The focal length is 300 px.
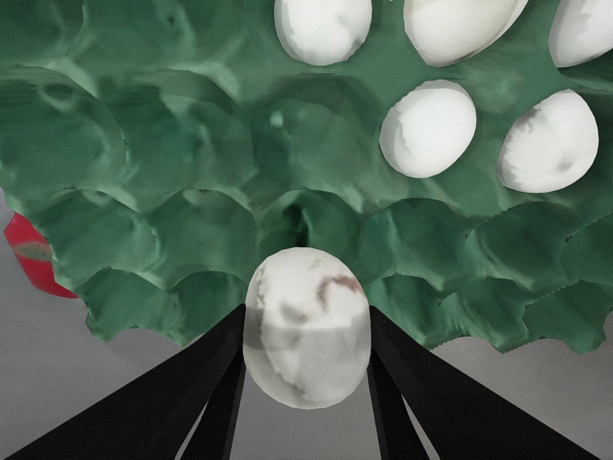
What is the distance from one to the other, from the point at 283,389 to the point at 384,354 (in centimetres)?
3.2

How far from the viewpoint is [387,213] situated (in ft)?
0.609

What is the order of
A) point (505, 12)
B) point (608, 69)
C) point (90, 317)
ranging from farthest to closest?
1. point (90, 317)
2. point (608, 69)
3. point (505, 12)

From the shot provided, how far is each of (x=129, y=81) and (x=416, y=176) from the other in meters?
0.126

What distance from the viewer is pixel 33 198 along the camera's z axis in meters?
0.135

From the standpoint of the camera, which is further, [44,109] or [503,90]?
[44,109]

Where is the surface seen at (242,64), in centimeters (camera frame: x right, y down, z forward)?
(-2.3, -5.8, 10.7)

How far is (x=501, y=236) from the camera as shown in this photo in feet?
0.602

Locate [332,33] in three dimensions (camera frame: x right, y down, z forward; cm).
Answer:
(0.9, -7.0, 10.7)

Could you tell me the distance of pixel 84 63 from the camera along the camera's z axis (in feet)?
0.349

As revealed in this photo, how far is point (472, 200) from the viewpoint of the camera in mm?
135

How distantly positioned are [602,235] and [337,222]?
0.158 meters

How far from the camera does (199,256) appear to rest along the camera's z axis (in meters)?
0.168

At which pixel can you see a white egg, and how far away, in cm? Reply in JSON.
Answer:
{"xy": [287, 352], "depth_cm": 8.8}

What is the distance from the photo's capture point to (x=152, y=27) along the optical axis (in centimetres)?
12.5

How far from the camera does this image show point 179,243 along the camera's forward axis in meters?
0.165

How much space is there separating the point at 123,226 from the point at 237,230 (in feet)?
0.225
